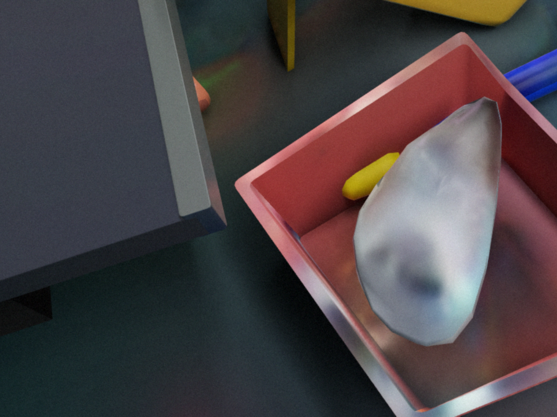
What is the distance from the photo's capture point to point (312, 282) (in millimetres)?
214

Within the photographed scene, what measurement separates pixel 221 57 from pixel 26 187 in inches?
5.92

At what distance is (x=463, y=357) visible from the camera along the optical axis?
0.798ft

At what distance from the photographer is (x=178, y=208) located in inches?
7.98

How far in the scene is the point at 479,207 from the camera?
203 millimetres

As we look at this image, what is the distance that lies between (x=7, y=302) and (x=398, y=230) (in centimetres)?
16.8

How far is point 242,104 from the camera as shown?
1.062 ft

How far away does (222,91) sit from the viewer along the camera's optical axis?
0.33 metres

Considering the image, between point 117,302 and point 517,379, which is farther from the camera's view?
point 117,302

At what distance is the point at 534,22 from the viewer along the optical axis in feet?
1.00

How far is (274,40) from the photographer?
33.7 cm

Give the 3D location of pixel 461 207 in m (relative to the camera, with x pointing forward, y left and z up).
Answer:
(0.203, -0.060, 0.000)

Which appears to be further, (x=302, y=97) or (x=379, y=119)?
(x=302, y=97)

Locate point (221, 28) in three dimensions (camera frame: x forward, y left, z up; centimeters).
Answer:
(34.9, 3.1, 10.0)

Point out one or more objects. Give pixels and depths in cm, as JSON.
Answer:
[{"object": "grey bag", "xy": [408, 277], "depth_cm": 19.8}]

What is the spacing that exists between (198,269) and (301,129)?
8.4 cm

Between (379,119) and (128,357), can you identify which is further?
(128,357)

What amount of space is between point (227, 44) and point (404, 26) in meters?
0.10
